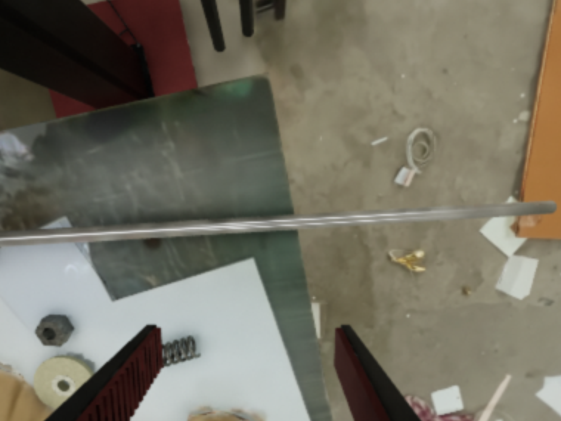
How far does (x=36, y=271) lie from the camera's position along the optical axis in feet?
0.999

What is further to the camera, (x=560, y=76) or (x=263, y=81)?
(x=560, y=76)

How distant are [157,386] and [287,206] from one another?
24.8 centimetres

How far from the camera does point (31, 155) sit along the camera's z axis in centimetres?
29.8

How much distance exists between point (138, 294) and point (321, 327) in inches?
35.59

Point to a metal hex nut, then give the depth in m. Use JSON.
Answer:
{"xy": [61, 331], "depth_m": 0.294}

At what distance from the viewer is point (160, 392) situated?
31.9 cm

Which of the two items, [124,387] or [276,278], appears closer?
[124,387]

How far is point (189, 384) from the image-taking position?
0.319m

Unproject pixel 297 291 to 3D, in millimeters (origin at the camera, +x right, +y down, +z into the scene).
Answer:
(17, 87, 315)

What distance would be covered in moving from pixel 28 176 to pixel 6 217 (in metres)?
0.051

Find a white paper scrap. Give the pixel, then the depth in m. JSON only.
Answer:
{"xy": [515, 269], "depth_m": 1.084}

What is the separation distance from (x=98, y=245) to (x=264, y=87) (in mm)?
231

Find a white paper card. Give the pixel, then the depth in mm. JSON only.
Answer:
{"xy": [499, 226], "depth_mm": 1094}

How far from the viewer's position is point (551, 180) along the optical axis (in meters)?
1.063

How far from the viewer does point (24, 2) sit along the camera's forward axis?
0.507 metres

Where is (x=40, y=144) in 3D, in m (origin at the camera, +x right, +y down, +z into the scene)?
(-0.236, -0.063, 0.297)

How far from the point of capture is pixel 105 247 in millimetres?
307

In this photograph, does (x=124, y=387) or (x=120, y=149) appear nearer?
(x=124, y=387)

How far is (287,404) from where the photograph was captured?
1.059 feet
